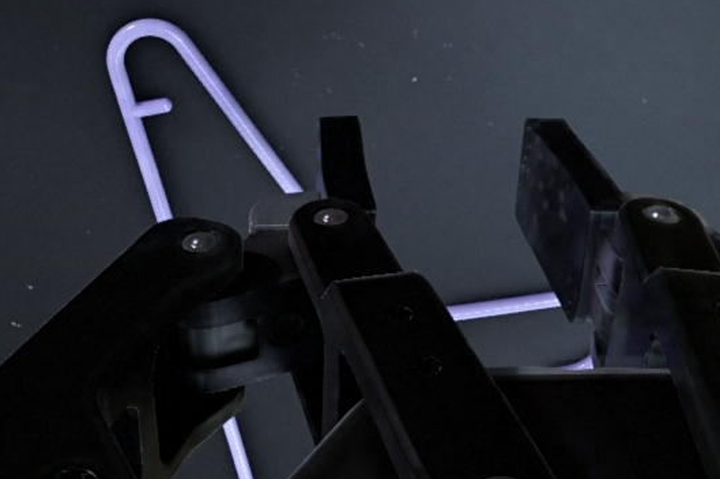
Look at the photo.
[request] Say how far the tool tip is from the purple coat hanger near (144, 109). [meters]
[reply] 0.225 meters.
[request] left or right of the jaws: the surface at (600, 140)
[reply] Right.
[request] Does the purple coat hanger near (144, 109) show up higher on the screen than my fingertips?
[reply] Yes.
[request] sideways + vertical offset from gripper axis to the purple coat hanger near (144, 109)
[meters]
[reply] 0.085 meters to the left, 0.066 meters down.
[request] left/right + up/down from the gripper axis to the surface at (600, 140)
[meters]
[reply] 0.111 meters to the right, 0.082 meters down.
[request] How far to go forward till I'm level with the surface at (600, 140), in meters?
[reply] 0.192 meters.
